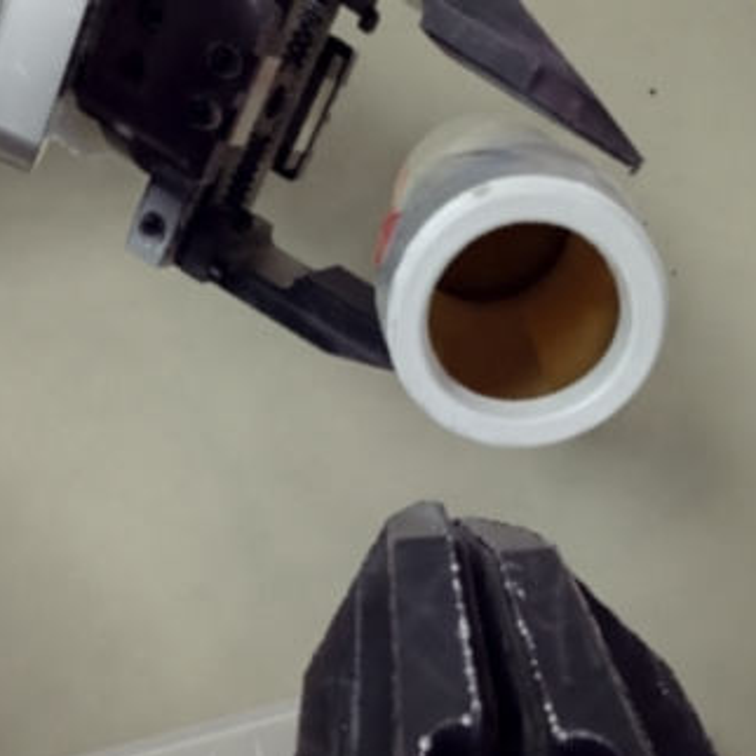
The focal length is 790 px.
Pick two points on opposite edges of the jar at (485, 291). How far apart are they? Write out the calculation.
Actual size ≈ 4.3 cm
Edge pixels: (385, 338), (640, 219)
Size in the image = sqrt((640 - 385)^2 + (338 - 219)^2) = 281 px
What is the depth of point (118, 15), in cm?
14.9
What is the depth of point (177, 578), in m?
0.244
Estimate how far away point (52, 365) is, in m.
0.259
